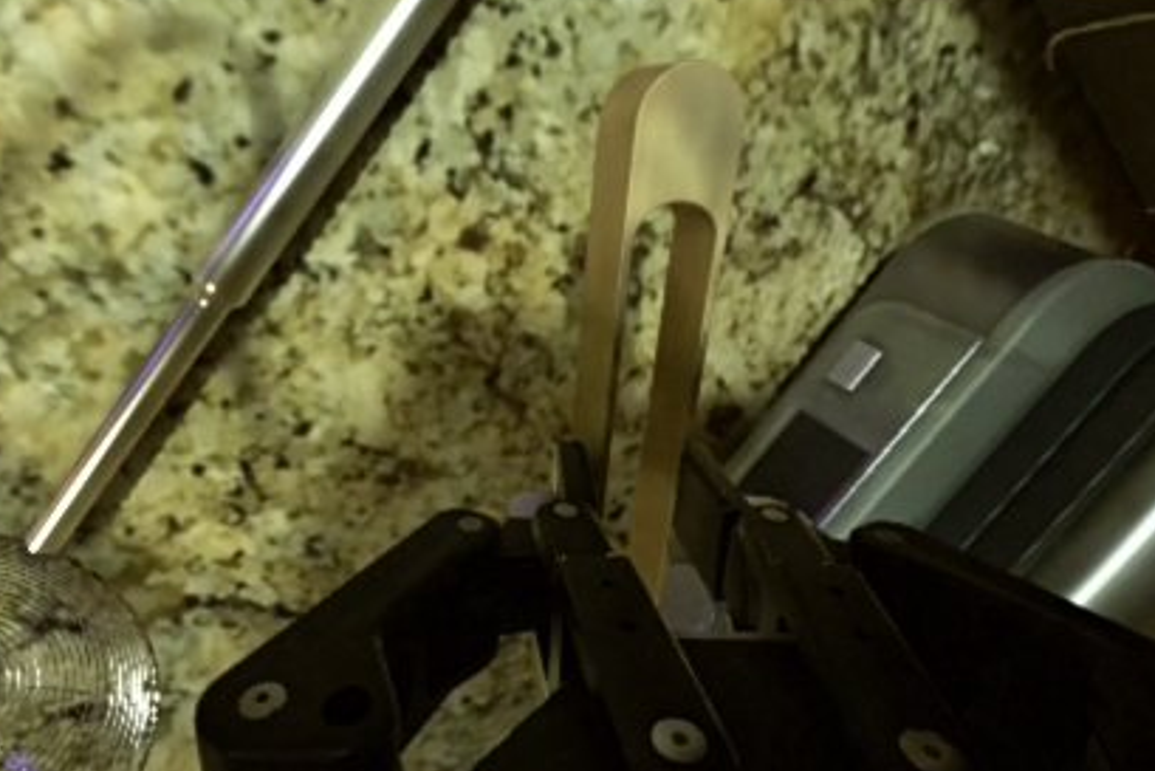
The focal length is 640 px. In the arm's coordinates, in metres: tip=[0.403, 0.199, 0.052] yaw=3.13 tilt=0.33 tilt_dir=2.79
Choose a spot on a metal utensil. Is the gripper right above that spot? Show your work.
Metal utensil: pixel (261, 227)
Where the gripper would land: (514, 351)
Offset right in the picture ≈ -0.088 m
Offset up in the picture ≈ 0.055 m
Picture right, in the arm's axes = (cos(yaw), sin(yaw)) = (cos(3.13), sin(3.13)) = (-1.000, 0.012)
Picture up, in the arm's axes = (-sin(yaw), cos(yaw)) = (-0.012, -1.000)
Move = offset right × picture right + offset up × picture up = -0.088 × (-1.000, 0.012) + 0.055 × (-0.012, -1.000) = (0.087, -0.056) m
Goal = tip + move = (0.403, 0.199) + (0.087, -0.056) = (0.490, 0.143) m
Length of the move = √(0.087² + (-0.056)²) = 0.103 m
Lined up (within 0.02 m)? 0.103 ≥ 0.02, so no
